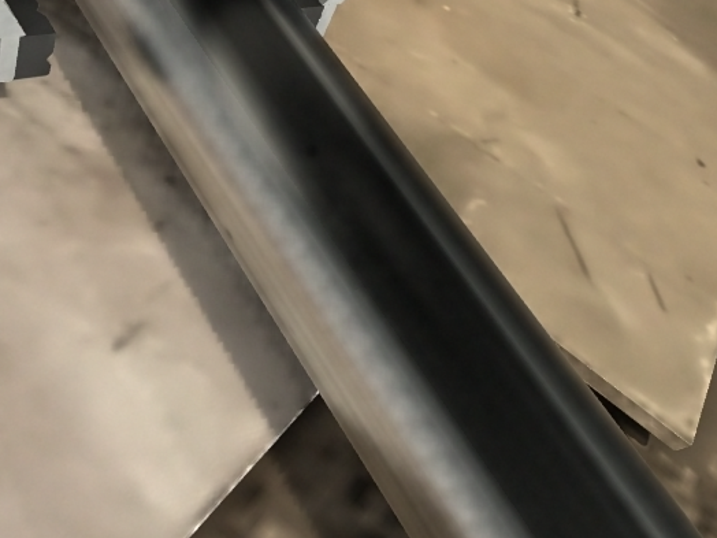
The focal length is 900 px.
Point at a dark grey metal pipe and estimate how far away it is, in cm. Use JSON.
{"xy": [561, 482], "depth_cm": 17.9}
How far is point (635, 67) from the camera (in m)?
0.411
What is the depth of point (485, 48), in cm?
36.9
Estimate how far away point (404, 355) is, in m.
0.192
